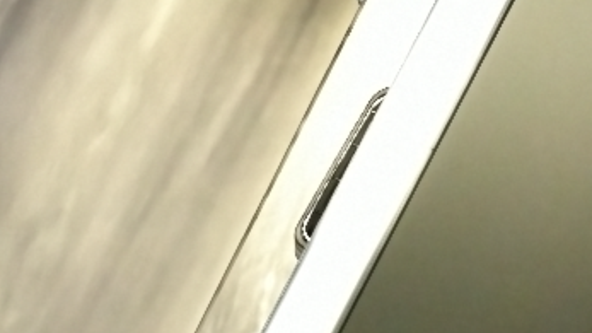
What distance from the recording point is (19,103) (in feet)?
10.449

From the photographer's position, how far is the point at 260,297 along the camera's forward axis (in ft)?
7.389

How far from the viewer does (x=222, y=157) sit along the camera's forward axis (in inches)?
124.91

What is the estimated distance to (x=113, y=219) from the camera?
10.366 feet

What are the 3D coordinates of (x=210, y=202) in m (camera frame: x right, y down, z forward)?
(-0.072, 0.030, 3.163)

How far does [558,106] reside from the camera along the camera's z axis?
71.58 inches

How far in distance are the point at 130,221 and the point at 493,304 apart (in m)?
1.386

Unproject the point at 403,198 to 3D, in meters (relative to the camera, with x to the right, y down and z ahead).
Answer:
(0.052, 0.016, 1.807)

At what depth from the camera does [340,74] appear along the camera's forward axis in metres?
2.286

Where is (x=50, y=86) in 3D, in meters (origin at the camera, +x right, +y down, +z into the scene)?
(-0.210, -0.069, 3.188)

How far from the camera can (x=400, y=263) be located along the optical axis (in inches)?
70.81

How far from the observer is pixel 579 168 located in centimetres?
181.0

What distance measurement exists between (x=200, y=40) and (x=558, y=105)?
4.587ft

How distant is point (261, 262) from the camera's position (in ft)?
7.407
